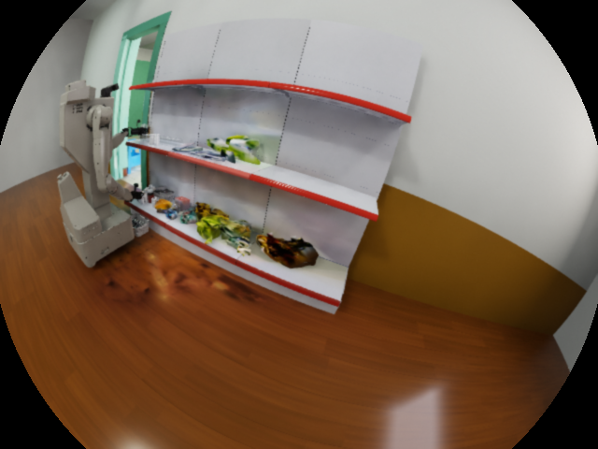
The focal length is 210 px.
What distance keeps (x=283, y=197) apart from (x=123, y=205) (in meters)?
1.854

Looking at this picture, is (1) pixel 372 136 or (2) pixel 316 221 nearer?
(1) pixel 372 136

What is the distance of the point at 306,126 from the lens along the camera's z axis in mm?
1224

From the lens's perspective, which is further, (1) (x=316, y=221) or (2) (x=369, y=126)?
(1) (x=316, y=221)

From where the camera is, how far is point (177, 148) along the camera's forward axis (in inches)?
50.38

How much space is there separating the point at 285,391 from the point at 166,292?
0.914 metres

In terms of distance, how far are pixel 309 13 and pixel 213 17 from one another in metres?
0.865

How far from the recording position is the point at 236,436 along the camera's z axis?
0.548 meters

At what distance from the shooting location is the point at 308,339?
1113 millimetres

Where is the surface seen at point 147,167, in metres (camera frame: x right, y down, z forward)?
(-1.707, -0.636, 1.915)

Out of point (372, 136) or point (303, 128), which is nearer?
point (372, 136)

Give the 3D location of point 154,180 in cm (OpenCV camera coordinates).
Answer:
(-147.8, -45.4, 180.3)

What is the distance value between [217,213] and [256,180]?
0.616 meters

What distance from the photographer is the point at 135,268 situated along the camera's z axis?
118.0 centimetres

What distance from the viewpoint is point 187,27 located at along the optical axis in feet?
3.819

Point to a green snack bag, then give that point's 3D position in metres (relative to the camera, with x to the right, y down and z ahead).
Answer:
(206, 225), at (-0.656, 0.010, 1.423)

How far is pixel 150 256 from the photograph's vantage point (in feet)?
4.363

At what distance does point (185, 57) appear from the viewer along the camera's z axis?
120.5 cm
